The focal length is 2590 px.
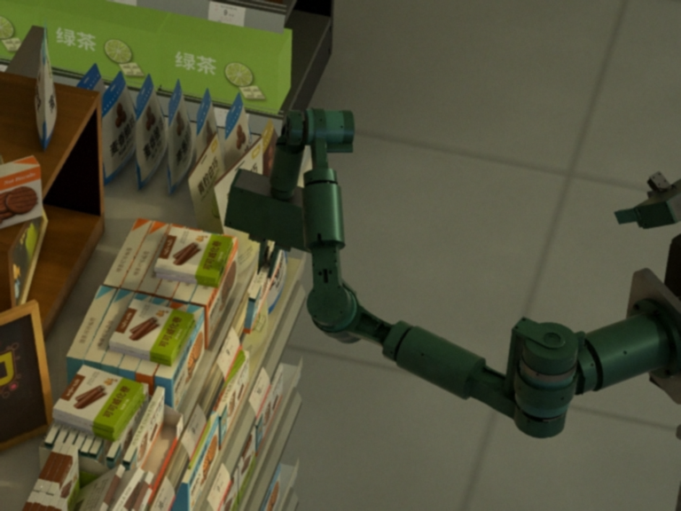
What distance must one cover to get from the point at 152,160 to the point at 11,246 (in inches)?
23.60

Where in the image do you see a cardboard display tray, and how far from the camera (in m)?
(173,417), 3.936 m

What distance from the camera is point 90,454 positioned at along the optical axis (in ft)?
12.45

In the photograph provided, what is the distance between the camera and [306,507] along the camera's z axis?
219.27 inches

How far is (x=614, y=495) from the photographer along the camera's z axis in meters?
5.63

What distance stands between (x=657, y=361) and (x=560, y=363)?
18.0 cm

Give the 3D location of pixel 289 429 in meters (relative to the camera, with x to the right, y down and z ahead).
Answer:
(-0.093, 0.318, 4.734)

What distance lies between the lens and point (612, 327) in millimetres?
3645

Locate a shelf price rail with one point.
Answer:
(215, 383)

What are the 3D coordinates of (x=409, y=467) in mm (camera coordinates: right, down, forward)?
(150, 464, 5667)

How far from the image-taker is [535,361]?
139.90 inches

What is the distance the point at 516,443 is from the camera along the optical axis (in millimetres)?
5735

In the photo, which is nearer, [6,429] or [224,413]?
[6,429]

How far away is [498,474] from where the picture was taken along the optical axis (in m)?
5.66

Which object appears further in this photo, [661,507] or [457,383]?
[661,507]

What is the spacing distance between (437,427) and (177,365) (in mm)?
1919

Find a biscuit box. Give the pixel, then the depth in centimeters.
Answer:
(164, 290), 403.4 centimeters

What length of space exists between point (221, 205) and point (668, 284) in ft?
2.49

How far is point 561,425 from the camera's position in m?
3.65

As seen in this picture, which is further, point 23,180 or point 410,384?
point 410,384
